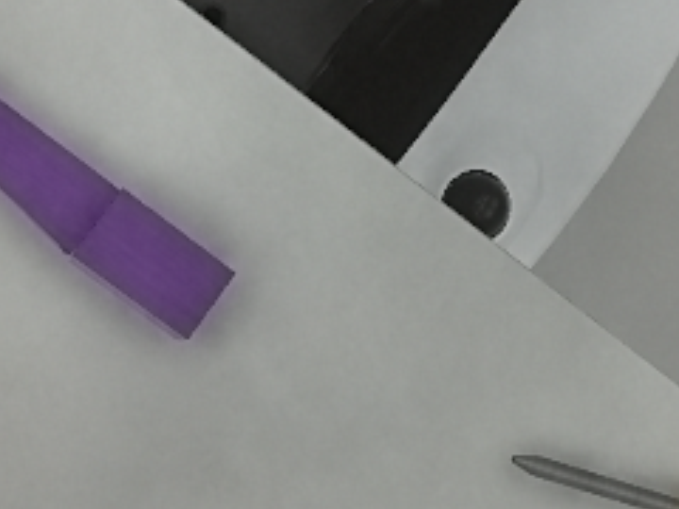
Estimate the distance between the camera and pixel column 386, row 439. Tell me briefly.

24.6 cm or so.

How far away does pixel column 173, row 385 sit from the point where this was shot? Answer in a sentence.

It's 22.6 cm away.

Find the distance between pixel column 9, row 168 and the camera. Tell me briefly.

Around 20.8 cm.

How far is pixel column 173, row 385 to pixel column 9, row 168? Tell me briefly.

6.7 cm or so.

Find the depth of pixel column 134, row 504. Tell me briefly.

About 22.0 cm from the camera.

